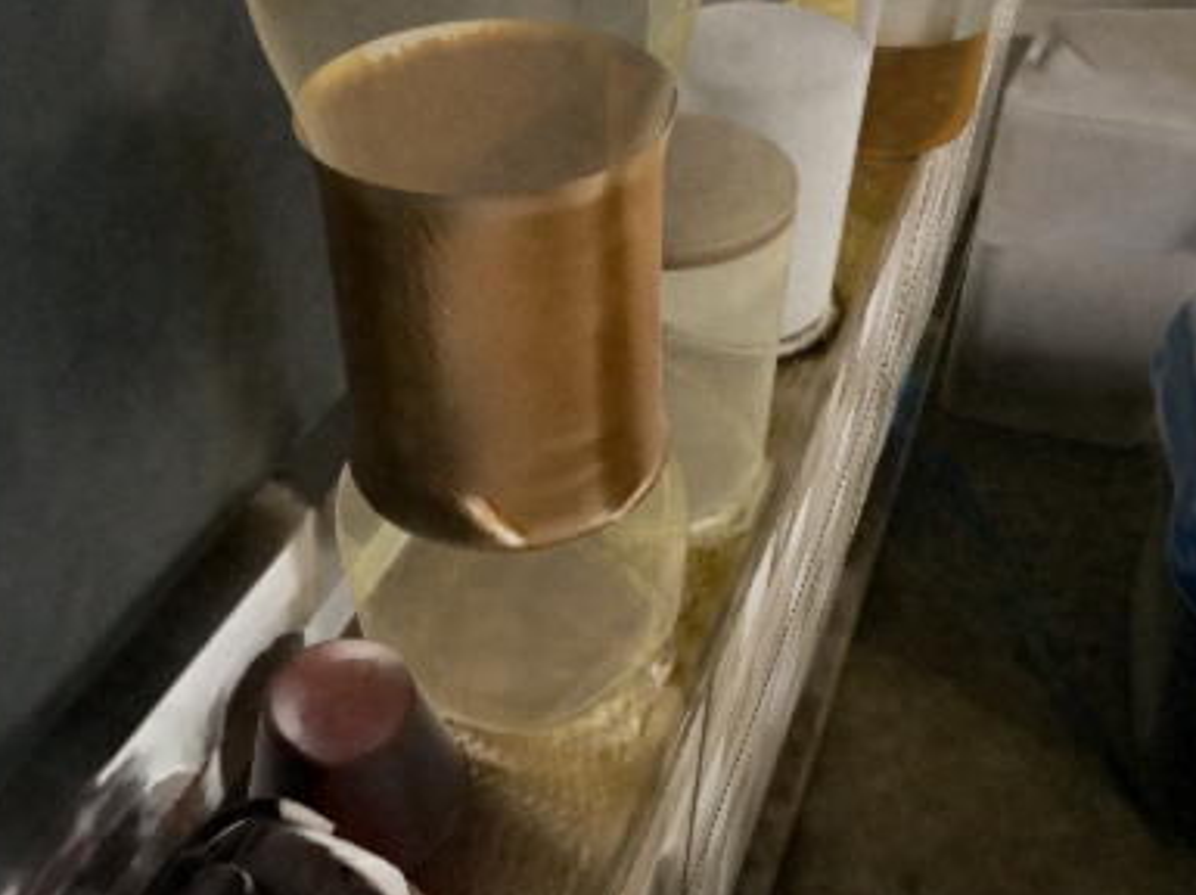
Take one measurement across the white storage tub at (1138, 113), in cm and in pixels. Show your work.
Actual span: about 30.3 cm
Edge pixels: (1082, 440), (1175, 9)
Span in pixels = sqrt((1175 - 1082)^2 + (440 - 9)^2) = 441 px
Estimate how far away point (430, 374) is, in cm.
18.6
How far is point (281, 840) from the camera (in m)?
0.185
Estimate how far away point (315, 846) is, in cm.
18.4
